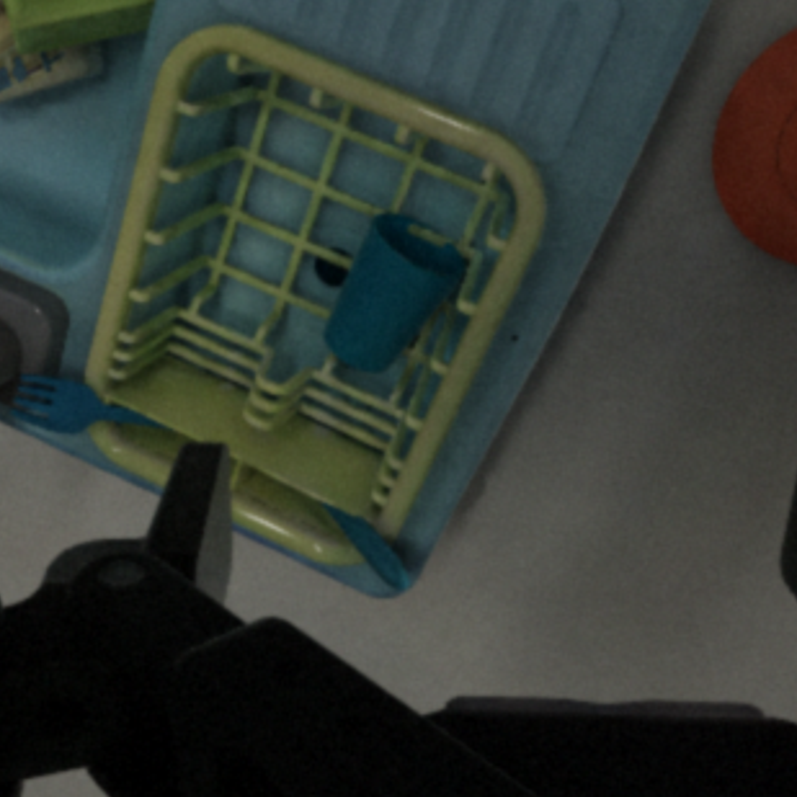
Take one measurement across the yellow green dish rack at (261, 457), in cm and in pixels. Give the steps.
True span ≈ 14.0 cm
Edge pixels: (124, 216), (474, 375)
Span in the image = √((474 − 124)² + (375 − 216)²) = 384 px
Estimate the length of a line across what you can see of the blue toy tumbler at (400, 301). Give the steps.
True span ≈ 3.5 cm
Edge pixels: (348, 275), (430, 316)
Span in the image = √((430 − 348)² + (316 − 275)²) = 92 px
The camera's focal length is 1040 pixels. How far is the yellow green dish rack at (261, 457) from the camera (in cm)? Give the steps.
Distance = focal length × true span ÷ span in the image = 1040 × 14.0 ÷ 384 = 37.9 cm
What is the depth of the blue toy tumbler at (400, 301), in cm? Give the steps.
Distance = focal length × true span ÷ span in the image = 1040 × 3.5 ÷ 92 = 39.6 cm
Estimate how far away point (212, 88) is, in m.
0.390
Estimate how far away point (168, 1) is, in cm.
35.2
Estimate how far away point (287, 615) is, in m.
0.574
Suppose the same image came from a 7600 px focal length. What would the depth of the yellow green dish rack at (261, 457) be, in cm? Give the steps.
Distance = focal length × true span ÷ span in the image = 7600 × 14.0 ÷ 384 = 277.1 cm
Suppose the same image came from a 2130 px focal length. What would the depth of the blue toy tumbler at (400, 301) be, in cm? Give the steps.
Distance = focal length × true span ÷ span in the image = 2130 × 3.5 ÷ 92 = 81.0 cm
